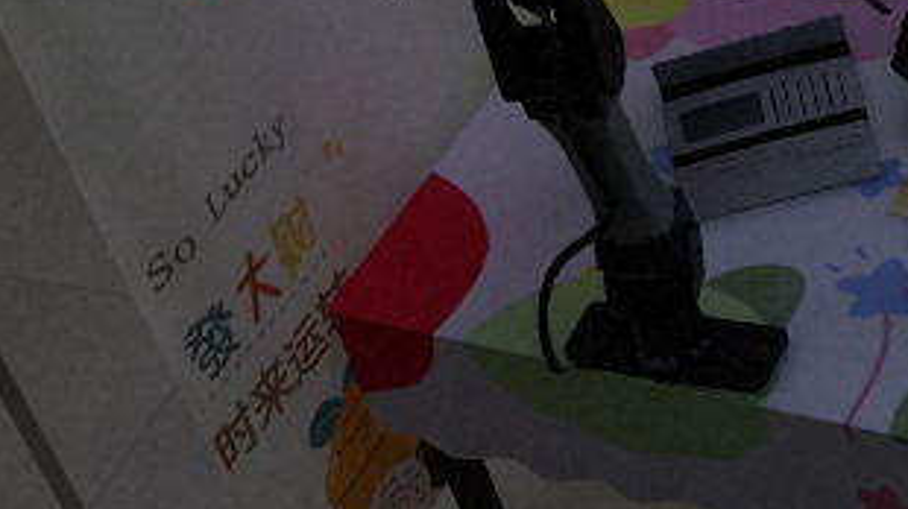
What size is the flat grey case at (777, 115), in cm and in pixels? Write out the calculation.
Actual size ≈ 19.3 cm
Opposite edges: (668, 144), (863, 93)
Apparent size = √((863 − 668)² + (144 − 93)²) = 202 px
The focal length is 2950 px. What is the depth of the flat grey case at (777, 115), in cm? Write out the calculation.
Distance = focal length × actual size / apparent size = 2950 × 19.3 / 202 = 281.9 cm
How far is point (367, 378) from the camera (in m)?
2.871
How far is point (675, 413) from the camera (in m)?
2.645
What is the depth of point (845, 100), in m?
2.828
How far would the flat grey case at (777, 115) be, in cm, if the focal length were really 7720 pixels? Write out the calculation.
Distance = focal length × actual size / apparent size = 7720 × 19.3 / 202 = 737.6 cm
